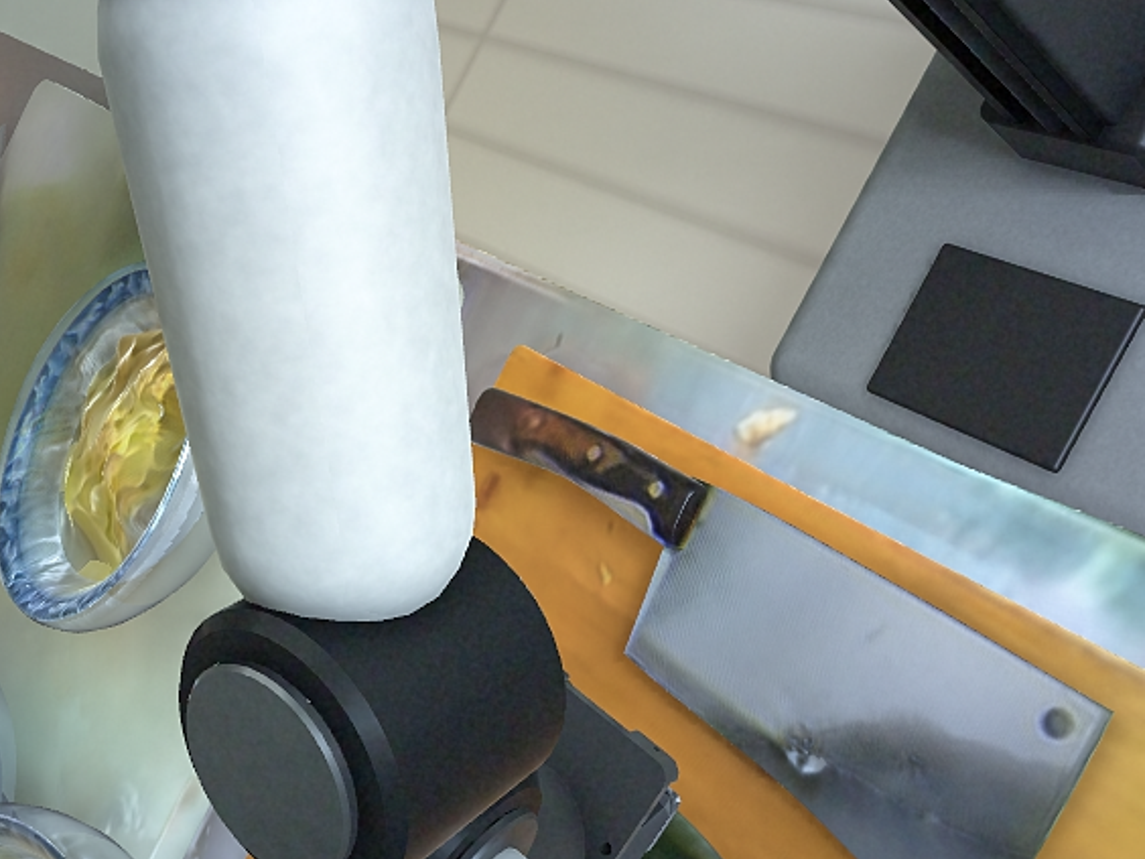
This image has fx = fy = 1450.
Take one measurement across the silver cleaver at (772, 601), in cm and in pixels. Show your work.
Physical span ≈ 8.3 cm
Edges: (702, 720), (811, 536)
Span in the image = √((811 - 702)² + (720 - 536)²) = 214 px
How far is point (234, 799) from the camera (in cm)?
29.1
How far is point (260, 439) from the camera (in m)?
0.260
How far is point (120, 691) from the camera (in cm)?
84.6
